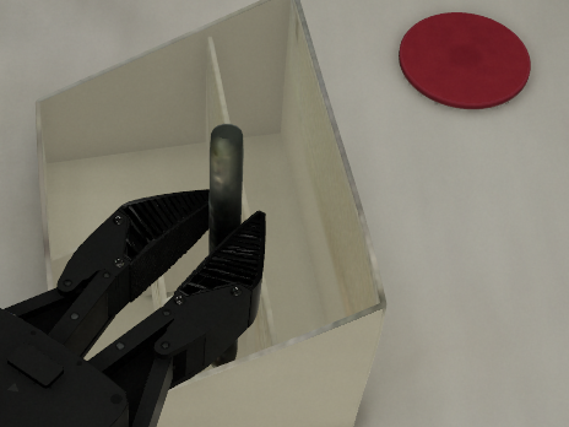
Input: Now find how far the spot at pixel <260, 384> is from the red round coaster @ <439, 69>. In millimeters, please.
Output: My estimate is 320 mm.
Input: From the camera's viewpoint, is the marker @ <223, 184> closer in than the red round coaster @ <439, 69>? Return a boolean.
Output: true
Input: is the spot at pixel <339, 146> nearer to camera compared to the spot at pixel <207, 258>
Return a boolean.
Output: false
